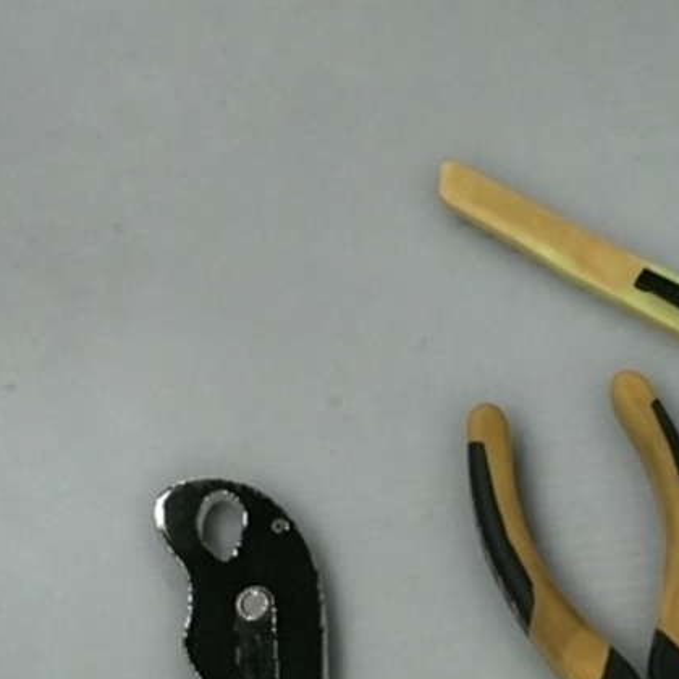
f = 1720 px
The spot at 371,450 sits forty-five centimetres from the camera.
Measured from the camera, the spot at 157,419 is forty-six centimetres away.
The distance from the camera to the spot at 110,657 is forty-three centimetres.
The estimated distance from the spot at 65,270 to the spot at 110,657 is twelve centimetres.
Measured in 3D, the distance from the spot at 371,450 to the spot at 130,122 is thirteen centimetres.
